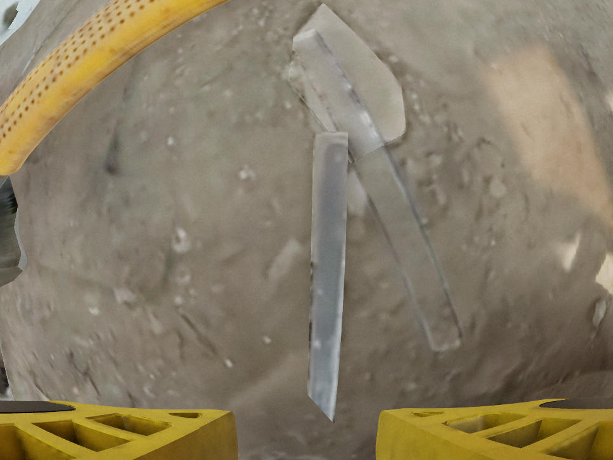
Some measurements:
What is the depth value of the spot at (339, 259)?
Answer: Roughly 10.1 centimeters.
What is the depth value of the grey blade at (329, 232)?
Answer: Roughly 10.1 centimeters.
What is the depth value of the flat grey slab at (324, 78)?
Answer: Roughly 9.8 centimeters.
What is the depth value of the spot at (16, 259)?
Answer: Roughly 9.7 centimeters.
